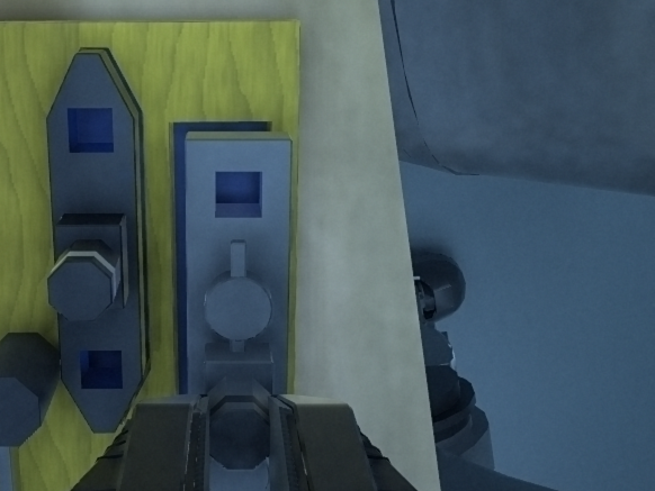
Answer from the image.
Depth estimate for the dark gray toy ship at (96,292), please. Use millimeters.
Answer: 141 millimeters
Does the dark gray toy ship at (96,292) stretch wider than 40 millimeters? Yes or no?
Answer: no
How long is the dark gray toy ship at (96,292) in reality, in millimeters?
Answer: 70 millimeters
